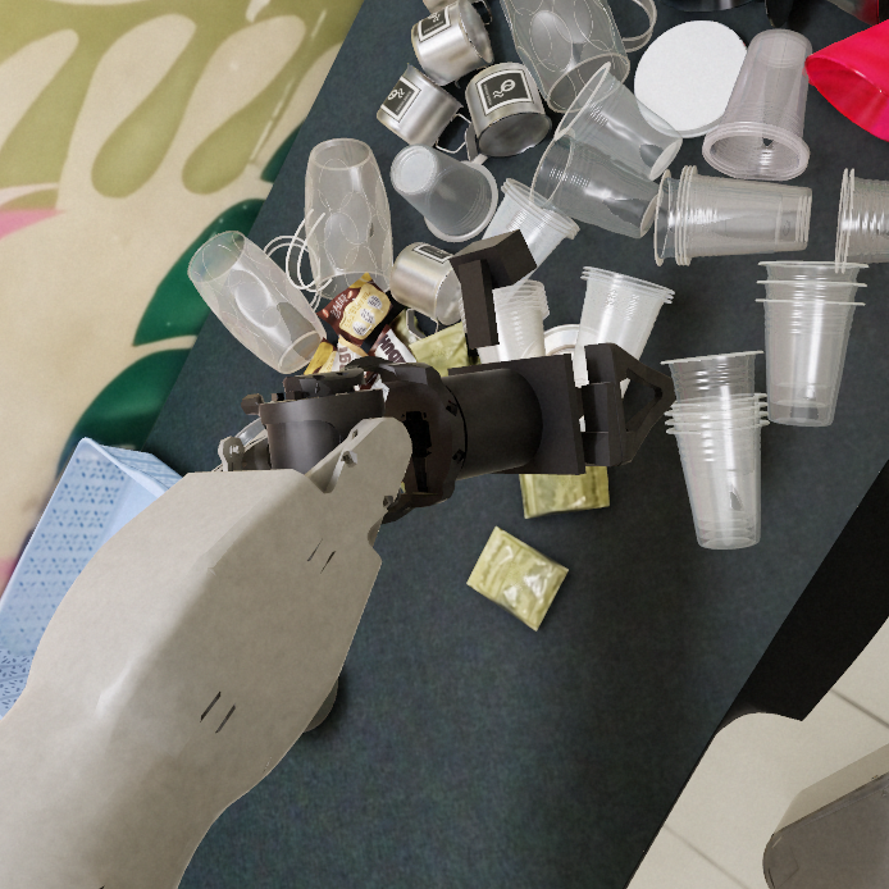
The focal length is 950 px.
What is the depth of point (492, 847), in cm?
71.4
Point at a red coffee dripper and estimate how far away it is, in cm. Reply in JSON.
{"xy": [883, 80], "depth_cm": 57.7}
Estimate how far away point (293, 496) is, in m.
0.40
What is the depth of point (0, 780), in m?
0.33
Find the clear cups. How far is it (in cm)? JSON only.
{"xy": [737, 138], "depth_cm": 68.7}
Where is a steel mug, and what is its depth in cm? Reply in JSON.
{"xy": [454, 51], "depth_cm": 76.6}
